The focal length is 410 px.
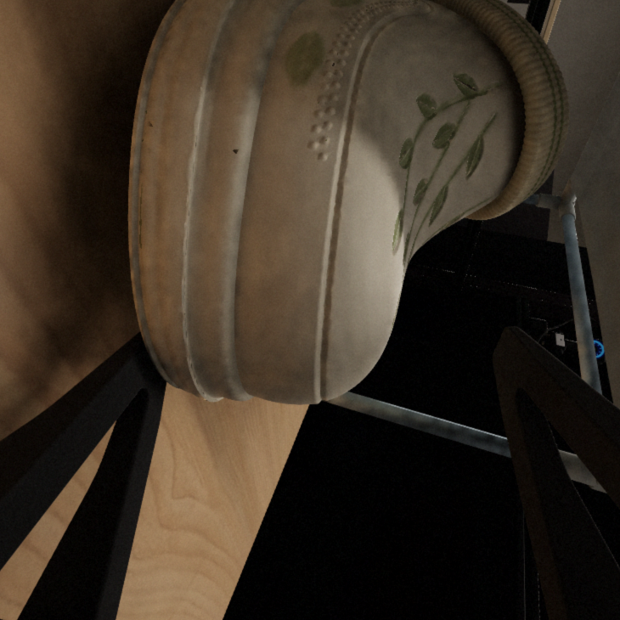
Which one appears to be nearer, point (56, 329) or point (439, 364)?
point (56, 329)

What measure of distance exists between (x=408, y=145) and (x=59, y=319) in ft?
0.330

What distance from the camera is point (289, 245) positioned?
8.3 cm

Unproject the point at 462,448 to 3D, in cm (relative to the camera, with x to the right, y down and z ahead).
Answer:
(46.3, 41.2, 126.7)

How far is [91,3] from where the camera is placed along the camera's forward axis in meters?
0.088

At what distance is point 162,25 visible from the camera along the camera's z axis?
0.086 metres

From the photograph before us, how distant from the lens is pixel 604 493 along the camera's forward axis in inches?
45.92

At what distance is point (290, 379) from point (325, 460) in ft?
4.131

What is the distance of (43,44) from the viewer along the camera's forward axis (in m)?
0.082

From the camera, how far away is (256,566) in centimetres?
113.0

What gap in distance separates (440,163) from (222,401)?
0.507ft

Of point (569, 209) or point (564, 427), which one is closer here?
point (564, 427)

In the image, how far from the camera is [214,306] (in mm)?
88

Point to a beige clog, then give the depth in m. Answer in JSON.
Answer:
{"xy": [300, 112], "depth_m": 0.084}

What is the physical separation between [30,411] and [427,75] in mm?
139

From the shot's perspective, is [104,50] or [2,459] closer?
[2,459]

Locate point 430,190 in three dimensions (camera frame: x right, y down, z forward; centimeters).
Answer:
(4.0, -4.0, 13.1)

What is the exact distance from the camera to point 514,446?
10.3 cm
